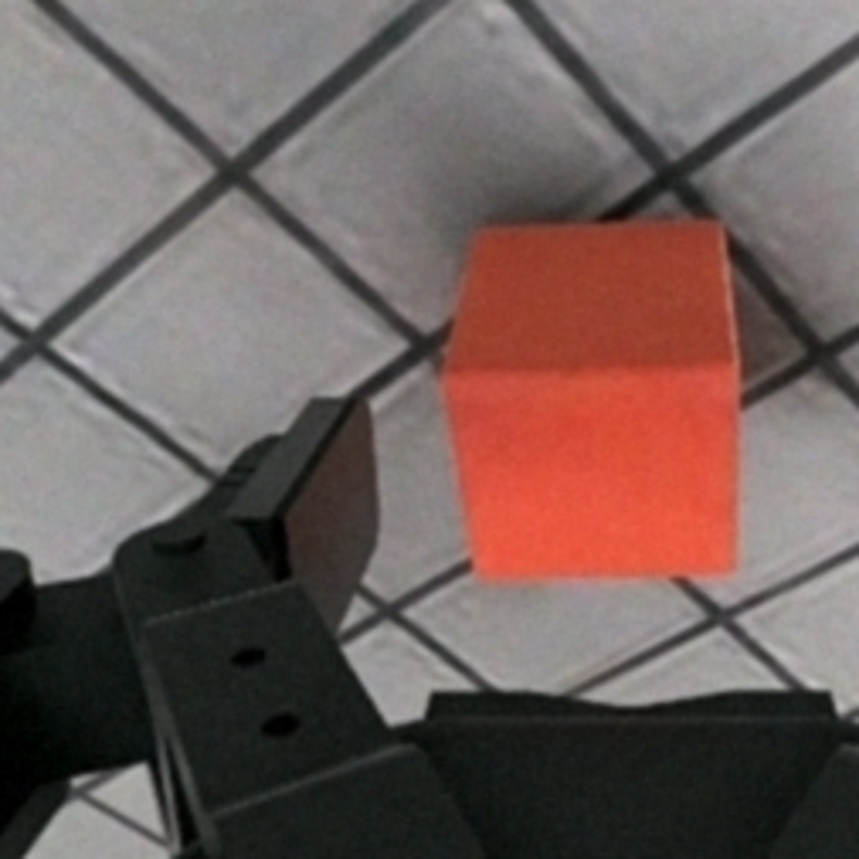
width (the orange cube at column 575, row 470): 3.5 centimetres
